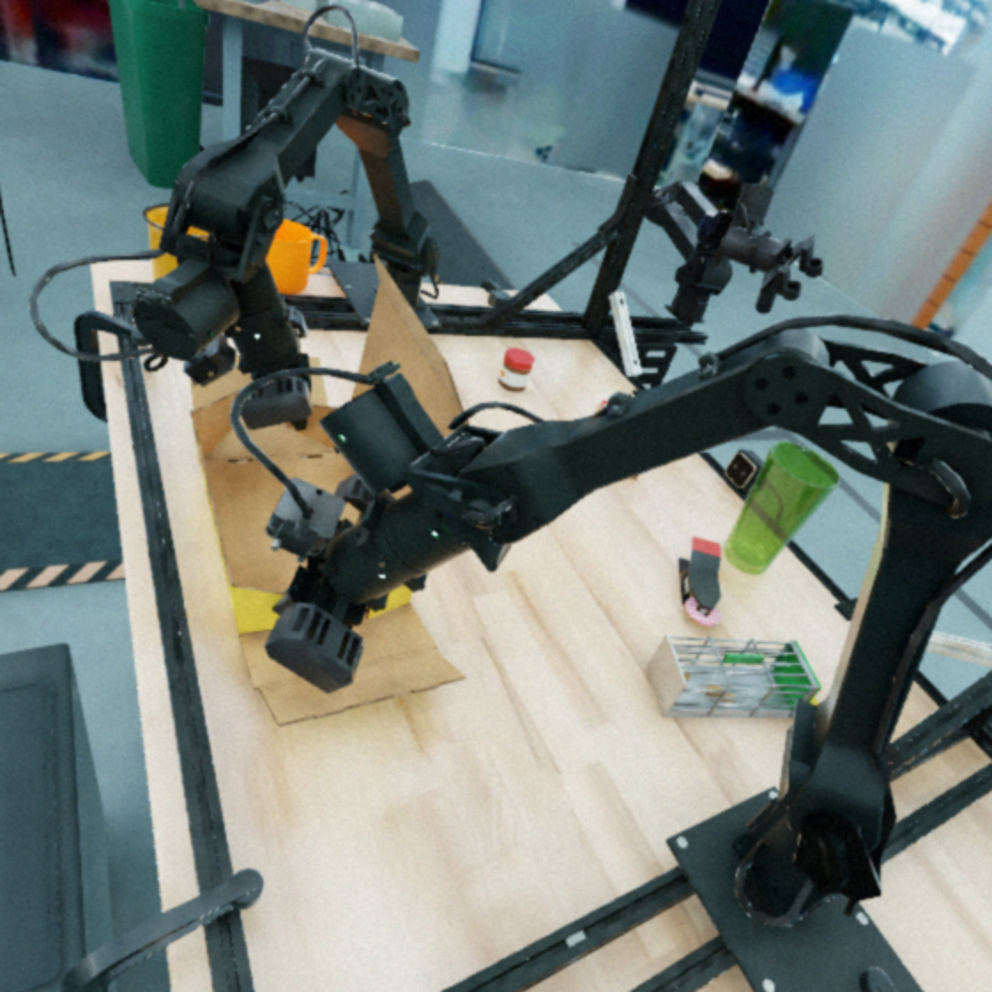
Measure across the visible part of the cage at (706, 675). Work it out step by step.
Real span ≈ 16.4 cm
Endpoints: (648, 675), (814, 675)
Span in pixels = 814 - 648 = 166 px
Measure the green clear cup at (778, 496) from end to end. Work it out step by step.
Real span ≈ 17.1 cm
Endpoints: (725, 558), (816, 452)
Span in pixels = √((816 - 725)² + (558 - 452)²) = 140 px
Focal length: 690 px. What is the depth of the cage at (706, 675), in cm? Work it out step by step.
Distance = focal length × real span / span in pixels = 690 × 16.4 / 166 = 68.2 cm
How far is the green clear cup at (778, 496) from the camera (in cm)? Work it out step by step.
Distance = focal length × real span / span in pixels = 690 × 17.1 / 140 = 84.3 cm
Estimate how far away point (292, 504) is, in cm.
47.5
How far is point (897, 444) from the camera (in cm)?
31.4
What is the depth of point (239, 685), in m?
0.554
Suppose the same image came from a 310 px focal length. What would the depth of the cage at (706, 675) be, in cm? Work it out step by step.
Distance = focal length × real span / span in pixels = 310 × 16.4 / 166 = 30.6 cm
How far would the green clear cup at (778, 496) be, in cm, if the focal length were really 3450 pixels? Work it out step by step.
Distance = focal length × real span / span in pixels = 3450 × 17.1 / 140 = 421.4 cm
